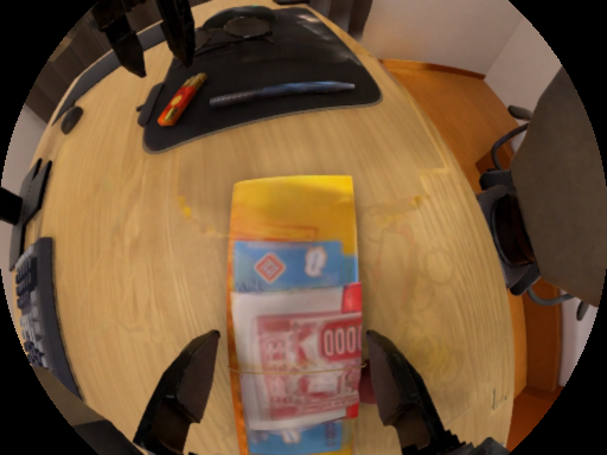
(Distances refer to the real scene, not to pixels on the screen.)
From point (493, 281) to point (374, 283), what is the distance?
0.397 ft

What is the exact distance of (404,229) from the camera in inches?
5.50

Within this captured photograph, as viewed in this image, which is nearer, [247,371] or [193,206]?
[247,371]

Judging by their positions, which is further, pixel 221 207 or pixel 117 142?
pixel 117 142

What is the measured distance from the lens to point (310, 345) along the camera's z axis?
0.11 metres

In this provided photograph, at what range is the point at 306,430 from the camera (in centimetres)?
9.0

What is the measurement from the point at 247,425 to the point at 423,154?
246 mm

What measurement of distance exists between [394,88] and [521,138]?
125.4 centimetres

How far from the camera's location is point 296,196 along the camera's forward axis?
123 millimetres

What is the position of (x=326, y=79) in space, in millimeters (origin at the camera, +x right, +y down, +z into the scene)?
(24, -151, 178)

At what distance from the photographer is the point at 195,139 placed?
0.16m

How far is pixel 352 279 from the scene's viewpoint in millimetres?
118

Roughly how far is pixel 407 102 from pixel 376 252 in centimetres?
16.6

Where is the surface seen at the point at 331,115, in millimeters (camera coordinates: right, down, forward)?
(25, -99, 167)

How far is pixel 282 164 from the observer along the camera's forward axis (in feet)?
0.50

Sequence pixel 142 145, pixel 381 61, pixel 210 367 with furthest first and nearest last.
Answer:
pixel 381 61
pixel 142 145
pixel 210 367

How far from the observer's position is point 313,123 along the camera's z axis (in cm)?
16.4
